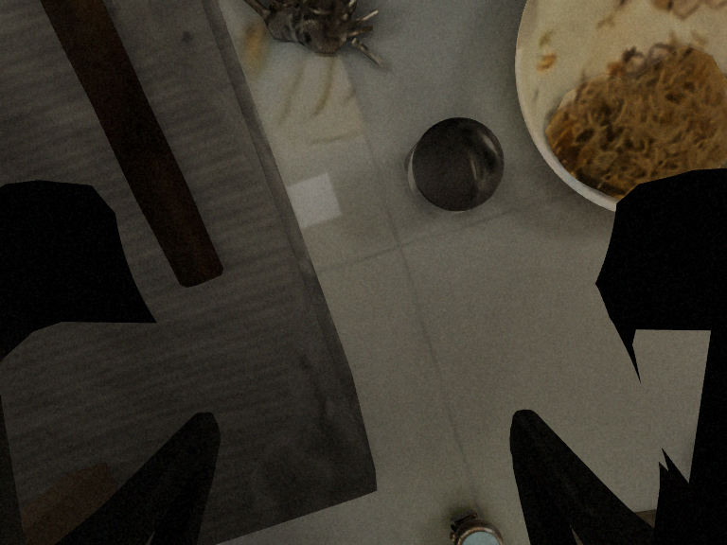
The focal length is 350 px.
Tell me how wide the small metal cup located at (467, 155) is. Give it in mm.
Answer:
Roughly 68 millimeters
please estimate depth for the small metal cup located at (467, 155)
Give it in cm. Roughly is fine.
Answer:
Roughly 29 centimeters
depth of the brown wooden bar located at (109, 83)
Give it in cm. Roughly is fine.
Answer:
Roughly 25 centimeters
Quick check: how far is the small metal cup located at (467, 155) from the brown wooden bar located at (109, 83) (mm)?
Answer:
Roughly 274 millimeters
